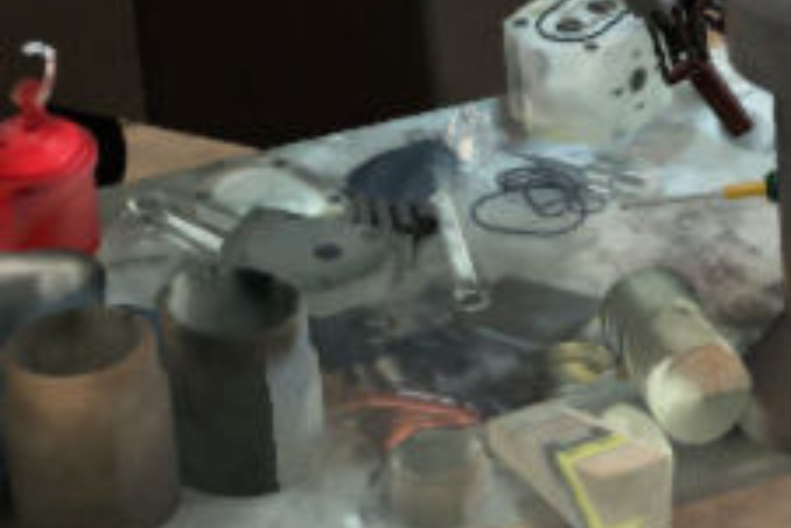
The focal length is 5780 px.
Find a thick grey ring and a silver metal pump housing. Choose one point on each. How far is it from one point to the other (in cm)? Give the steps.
Thick grey ring: pixel (439, 487), depth ≈ 399.5 cm
Silver metal pump housing: pixel (600, 85), depth ≈ 442.2 cm
Gap across the image ≈ 29.7 cm
Depth gap = 442.2 − 399.5 = 42.7 cm
Straight-line distance = √(gap across the image² + depth gap²) = √(29.7² + 42.7²) = 52.0 cm
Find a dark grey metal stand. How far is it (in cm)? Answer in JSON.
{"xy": [785, 15], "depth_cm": 391.5}
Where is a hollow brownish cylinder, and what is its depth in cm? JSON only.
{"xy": [82, 459], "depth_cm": 396.0}
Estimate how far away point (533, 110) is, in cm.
445.4
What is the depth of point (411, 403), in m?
4.139
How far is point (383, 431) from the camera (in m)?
4.108
